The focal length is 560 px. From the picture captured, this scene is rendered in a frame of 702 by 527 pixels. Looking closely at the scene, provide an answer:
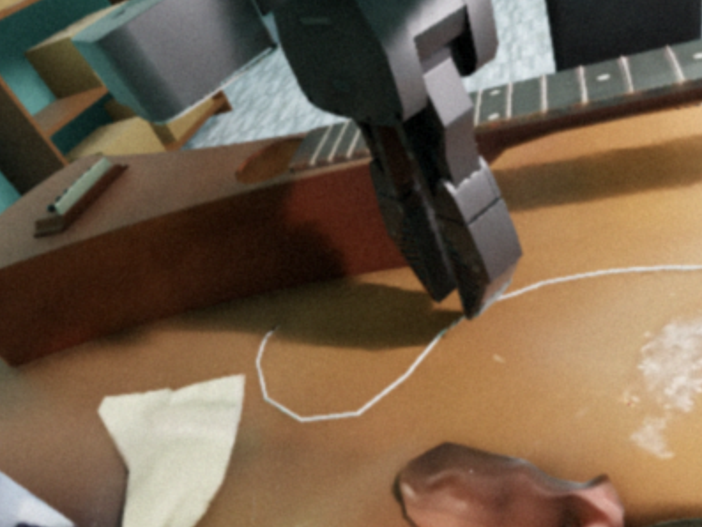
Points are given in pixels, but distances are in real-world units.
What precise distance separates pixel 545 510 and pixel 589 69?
247 mm

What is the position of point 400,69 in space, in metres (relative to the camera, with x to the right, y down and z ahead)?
(0.018, -0.070, 0.205)

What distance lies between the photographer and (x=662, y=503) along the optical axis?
22.0cm

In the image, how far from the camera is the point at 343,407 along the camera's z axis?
32.5 cm

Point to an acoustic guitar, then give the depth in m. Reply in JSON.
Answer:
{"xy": [282, 191], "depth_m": 0.381}

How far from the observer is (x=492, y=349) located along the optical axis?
316mm

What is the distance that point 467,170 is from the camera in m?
0.252

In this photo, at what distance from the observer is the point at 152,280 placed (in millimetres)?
446

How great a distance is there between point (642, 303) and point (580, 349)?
0.150ft

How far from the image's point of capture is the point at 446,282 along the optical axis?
0.333m

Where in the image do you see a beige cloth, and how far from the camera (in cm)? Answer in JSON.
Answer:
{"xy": [170, 469], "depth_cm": 33.3}

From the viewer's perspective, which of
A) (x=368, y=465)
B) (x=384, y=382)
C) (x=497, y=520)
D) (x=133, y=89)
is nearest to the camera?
(x=133, y=89)

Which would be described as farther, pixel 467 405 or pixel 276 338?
pixel 276 338

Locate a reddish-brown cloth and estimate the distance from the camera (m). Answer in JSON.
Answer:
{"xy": [458, 501], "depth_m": 0.248}

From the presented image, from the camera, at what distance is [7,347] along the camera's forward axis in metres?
0.486

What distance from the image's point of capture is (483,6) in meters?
0.217

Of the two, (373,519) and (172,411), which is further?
(172,411)

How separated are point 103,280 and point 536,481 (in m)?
0.354

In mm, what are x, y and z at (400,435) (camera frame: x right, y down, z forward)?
(27, 92, 295)
